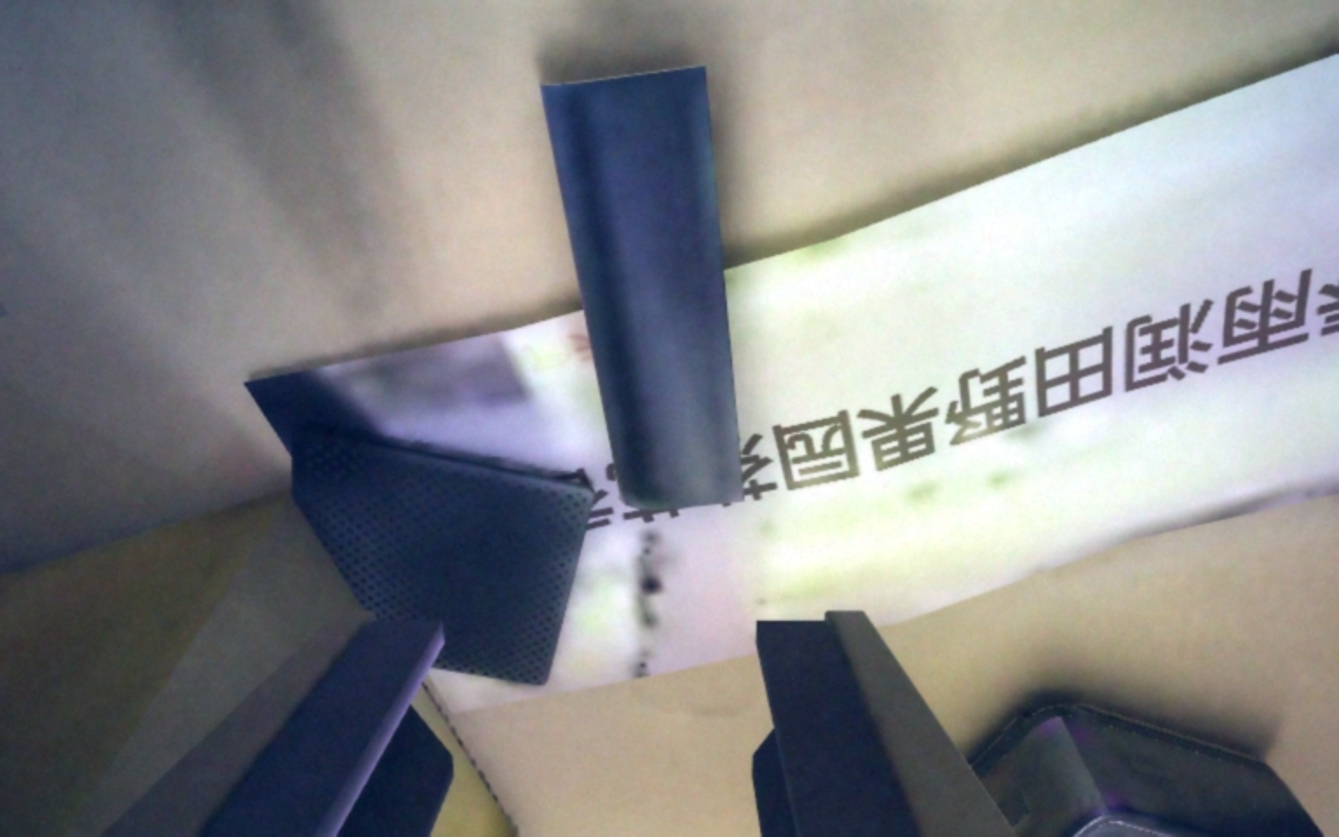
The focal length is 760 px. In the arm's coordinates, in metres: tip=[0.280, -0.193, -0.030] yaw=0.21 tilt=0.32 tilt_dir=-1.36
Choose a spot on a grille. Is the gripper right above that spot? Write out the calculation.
Grille: at (504, 543)
Going straight down, the gripper lands at: (624, 443)
Offset right in the picture ≈ -0.024 m
Offset up in the picture ≈ -0.025 m
Picture right, in the arm's axes = (cos(yaw), sin(yaw)) = (cos(0.21), sin(0.21)) = (0.978, 0.208)
Picture up, in the arm's axes = (-sin(yaw), cos(yaw)) = (-0.208, 0.978)
Move = offset right · picture right + offset up · picture up = -0.024 · (0.978, 0.208) + (-0.025) · (-0.208, 0.978) = (-0.018, -0.029) m
New position = tip + move = (0.280, -0.193) + (-0.018, -0.029) = (0.262, -0.222) m
Distance to move = √((-0.018)² + (-0.029)²) = 0.034 m
Lined up (within 0.02 m)? 0.034 ≥ 0.02, so no
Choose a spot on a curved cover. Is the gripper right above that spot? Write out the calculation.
Curved cover: at (679, 314)
Going straight down, the gripper lands at: (624, 443)
Offset right in the picture ≈ 0.009 m
Offset up in the picture ≈ 0.024 m
Picture right, in the arm's axes = (cos(yaw), sin(yaw)) = (cos(0.21), sin(0.21)) = (0.978, 0.208)
Picture up, in the arm's axes = (-sin(yaw), cos(yaw)) = (-0.208, 0.978)
Move = offset right · picture right + offset up · picture up = 0.009 · (0.978, 0.208) + 0.024 · (-0.208, 0.978) = (0.004, 0.025) m
New position = tip + move = (0.280, -0.193) + (0.004, 0.025) = (0.284, -0.168) m
Distance to move = √(0.004² + 0.025²) = 0.025 m
Lined up (within 0.02 m)? 0.025 ≥ 0.02, so no
